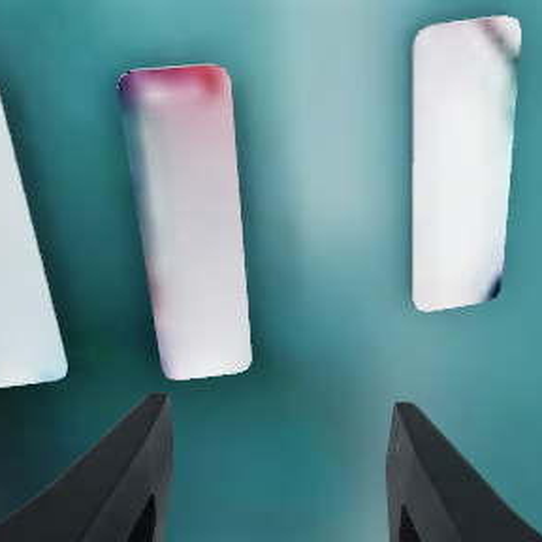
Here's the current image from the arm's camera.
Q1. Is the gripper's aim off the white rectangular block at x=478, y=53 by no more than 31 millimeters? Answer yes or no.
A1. no

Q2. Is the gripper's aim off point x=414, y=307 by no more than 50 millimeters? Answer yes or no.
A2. yes

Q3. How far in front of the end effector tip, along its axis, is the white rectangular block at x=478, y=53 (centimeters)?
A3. roughly 4.6 centimeters

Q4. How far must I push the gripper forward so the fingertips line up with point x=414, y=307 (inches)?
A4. roughly 1.9 inches

